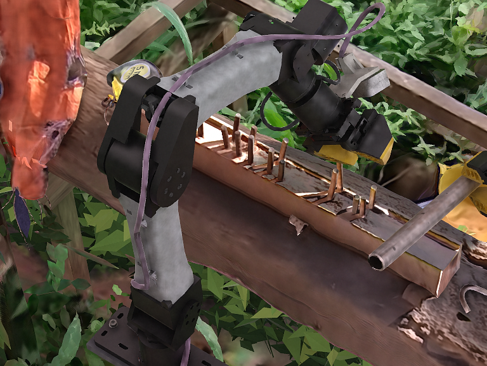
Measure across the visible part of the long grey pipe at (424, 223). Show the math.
Physical size ≈ 2.7 cm
Opposite edges: (416, 214), (430, 229)
Apparent size = √((430 - 416)² + (229 - 214)²) = 21 px
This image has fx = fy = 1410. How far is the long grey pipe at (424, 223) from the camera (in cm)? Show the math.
Distance from the camera = focal length · physical size / apparent size = 1410 · 2.7 / 21 = 181.3 cm
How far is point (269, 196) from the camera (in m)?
2.07
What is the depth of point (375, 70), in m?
1.86
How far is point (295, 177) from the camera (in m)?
2.05
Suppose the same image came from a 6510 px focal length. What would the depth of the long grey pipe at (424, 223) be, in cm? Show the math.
Distance from the camera = focal length · physical size / apparent size = 6510 · 2.7 / 21 = 837.0 cm
